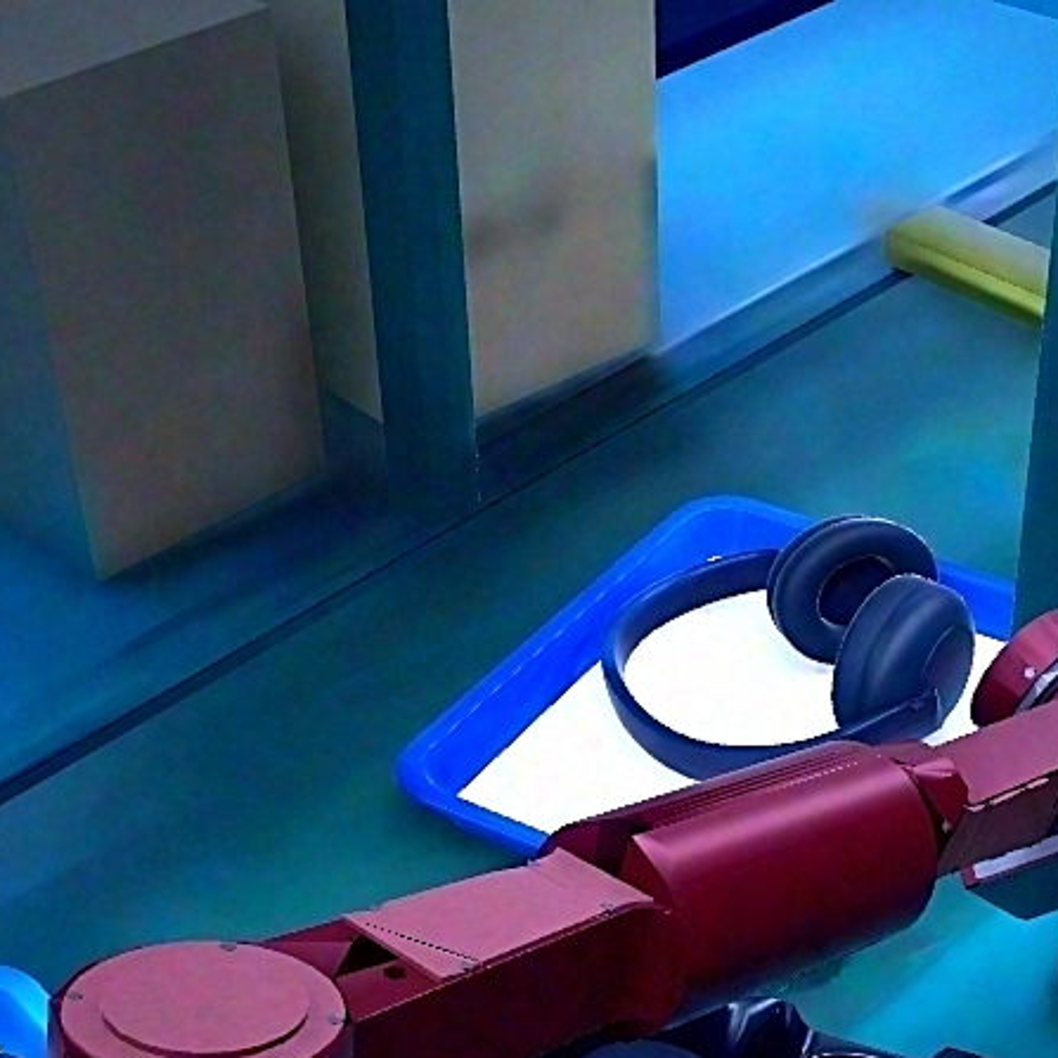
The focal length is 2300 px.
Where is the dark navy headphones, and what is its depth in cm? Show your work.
Position in the image: (855, 597)
Opposite edges: (603, 679), (969, 611)
Span in the image = √((969 − 603)² + (679 − 611)²) = 372 px
Actual span ≈ 19.8 cm
Distance from the camera = focal length × actual span / span in the image = 2300 × 19.8 / 372 = 122.4 cm
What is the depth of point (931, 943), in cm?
111.5
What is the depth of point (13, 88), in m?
1.19
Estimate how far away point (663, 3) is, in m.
2.12
